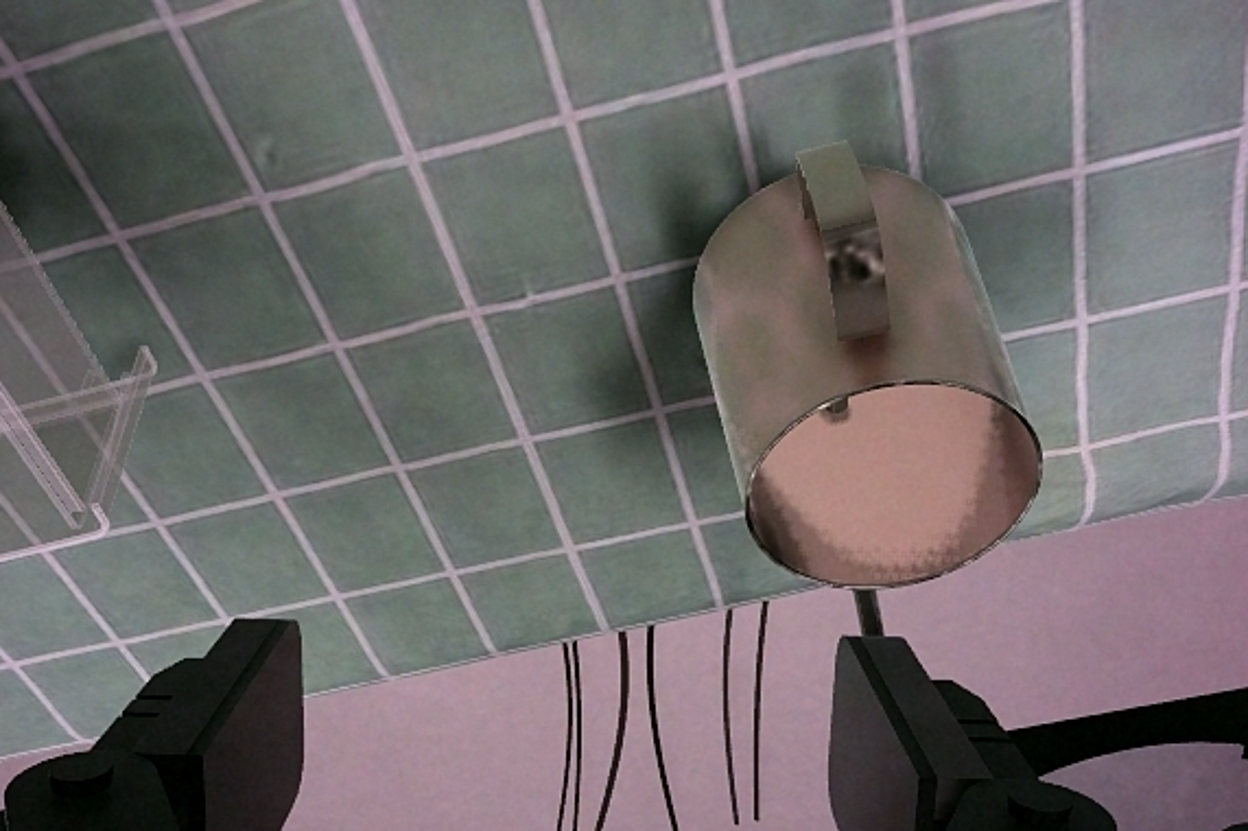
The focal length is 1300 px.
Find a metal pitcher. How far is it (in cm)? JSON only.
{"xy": [912, 390], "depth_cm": 34.6}
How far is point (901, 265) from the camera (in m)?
0.287
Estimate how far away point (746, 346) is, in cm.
29.3
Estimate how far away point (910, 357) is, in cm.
26.5
